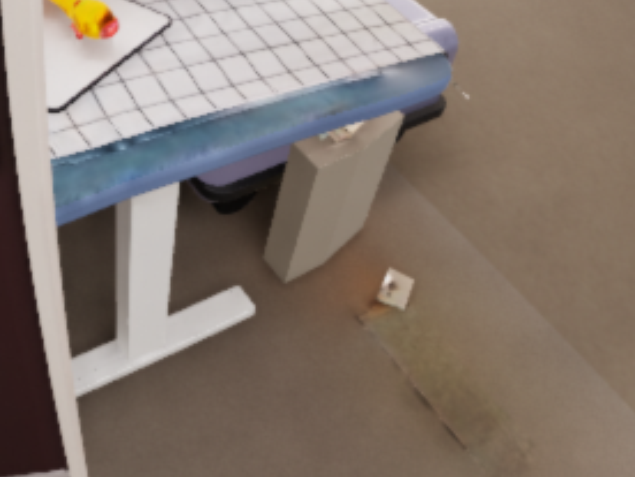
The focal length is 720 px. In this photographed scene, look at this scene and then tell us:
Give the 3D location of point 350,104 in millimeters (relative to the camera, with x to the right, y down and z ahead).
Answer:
(39, -152, 806)

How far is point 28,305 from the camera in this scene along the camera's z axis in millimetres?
616

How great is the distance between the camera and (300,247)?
57.64 inches

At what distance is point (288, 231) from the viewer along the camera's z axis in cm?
144.5

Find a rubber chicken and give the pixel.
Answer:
[93,10]

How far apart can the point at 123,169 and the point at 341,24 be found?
1.286 ft

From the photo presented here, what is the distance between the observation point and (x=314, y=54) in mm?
854

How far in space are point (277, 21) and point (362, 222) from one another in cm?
83.1

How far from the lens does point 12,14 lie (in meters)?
0.382

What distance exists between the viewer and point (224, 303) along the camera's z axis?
1.441 metres

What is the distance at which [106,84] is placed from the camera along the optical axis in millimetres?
742

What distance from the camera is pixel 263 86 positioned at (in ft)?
2.599

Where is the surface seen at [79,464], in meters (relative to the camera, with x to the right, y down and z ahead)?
(-0.312, 0.309, 0.895)

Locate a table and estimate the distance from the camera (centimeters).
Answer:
[242,130], 74.0 centimeters
